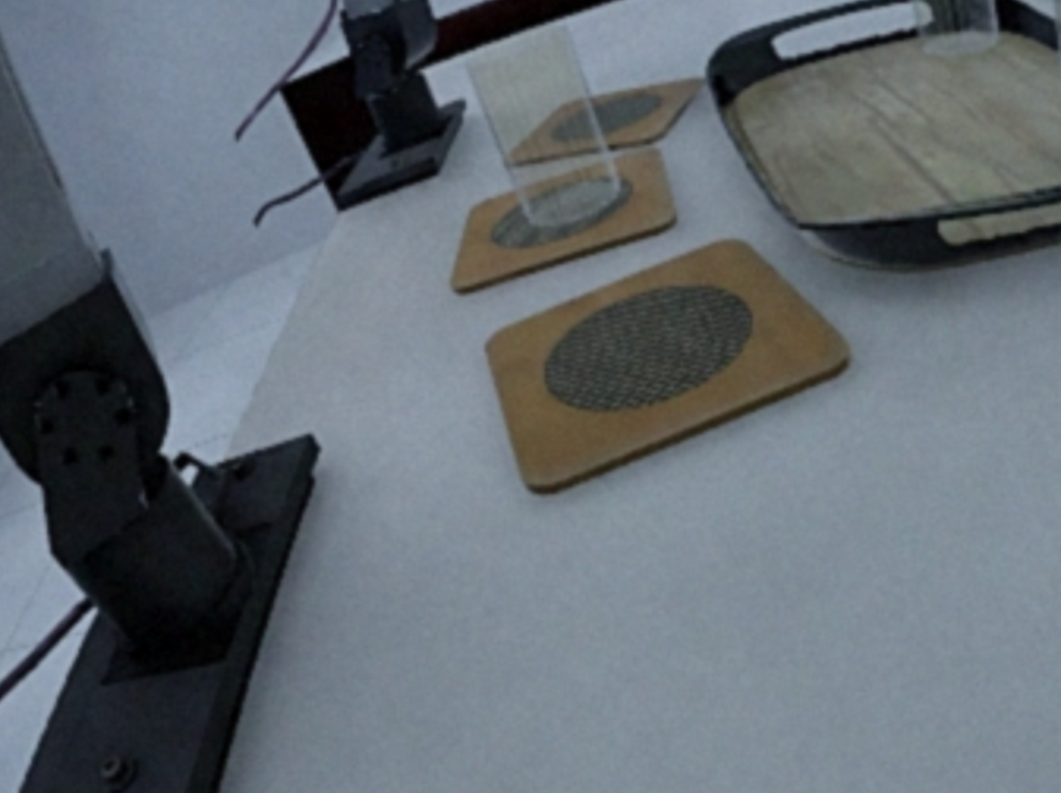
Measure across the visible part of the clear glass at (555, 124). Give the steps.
True span ~ 6.4 cm
Edges: (497, 144), (594, 111)
Span in pixels = sqrt((594 - 497)**2 + (144 - 111)**2) = 102 px
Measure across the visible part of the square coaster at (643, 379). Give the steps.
True span ~ 14.8 cm
Edges: (504, 421), (802, 298)
Span in pixels = sqrt((802 - 504)**2 + (421 - 298)**2) = 322 px
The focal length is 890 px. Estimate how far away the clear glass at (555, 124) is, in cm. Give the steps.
Depth = focal length * true span / span in pixels = 890 * 6.4 / 102 = 55.8 cm
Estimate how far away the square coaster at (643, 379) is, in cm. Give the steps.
Depth = focal length * true span / span in pixels = 890 * 14.8 / 322 = 40.9 cm
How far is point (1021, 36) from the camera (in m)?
0.629
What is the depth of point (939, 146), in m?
0.496
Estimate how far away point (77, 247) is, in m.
0.242
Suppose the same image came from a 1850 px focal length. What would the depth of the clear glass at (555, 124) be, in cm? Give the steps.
Depth = focal length * true span / span in pixels = 1850 * 6.4 / 102 = 116.1 cm
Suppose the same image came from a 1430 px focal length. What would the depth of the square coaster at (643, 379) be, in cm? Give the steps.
Depth = focal length * true span / span in pixels = 1430 * 14.8 / 322 = 65.7 cm
